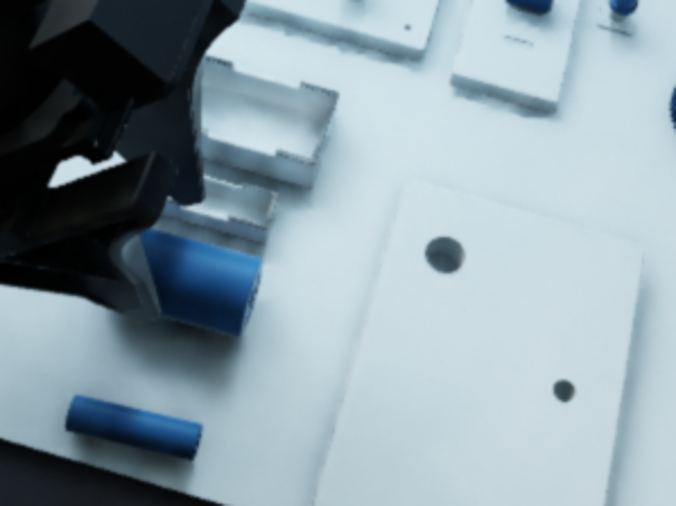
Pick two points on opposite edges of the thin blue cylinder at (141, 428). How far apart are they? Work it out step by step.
Physical span ≈ 5.0 cm
Endpoints: (67, 411), (198, 442)
Span in the image = √((198 − 67)² + (442 − 411)²) = 135 px
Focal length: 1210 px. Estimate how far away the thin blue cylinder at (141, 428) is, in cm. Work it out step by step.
Depth = focal length × physical span ÷ span in the image = 1210 × 5.0 ÷ 135 = 44.8 cm
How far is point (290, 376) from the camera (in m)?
0.482
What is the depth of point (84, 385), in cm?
47.1
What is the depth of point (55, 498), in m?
0.454
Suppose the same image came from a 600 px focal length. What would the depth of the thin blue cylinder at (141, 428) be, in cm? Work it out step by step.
Depth = focal length × physical span ÷ span in the image = 600 × 5.0 ÷ 135 = 22.2 cm
